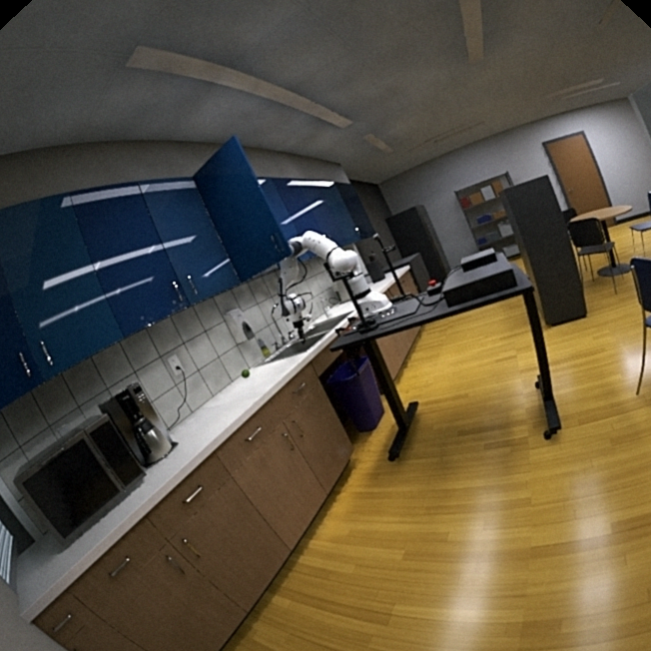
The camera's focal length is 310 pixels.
which one is more distant the microwave door at pixel (55, 484) or the cupboard door at pixel (62, 325)
Answer:
It's the cupboard door.
which one is more distant the cabinet door at pixel (206, 540) or point (109, 560)
Answer:
It's the cabinet door at pixel (206, 540).
which one is more distant point (428, 421) or point (244, 566)
Answer:
It's point (428, 421).
which one is more distant point (355, 410) or point (279, 363)
Answer:
It's point (355, 410).
which one is more distant point (435, 434) or point (102, 480)
Answer:
It's point (435, 434).
What distance is there between the cupboard door at pixel (62, 325) and the cabinet door at pixel (206, 540)?
Answer:
~1091 millimetres
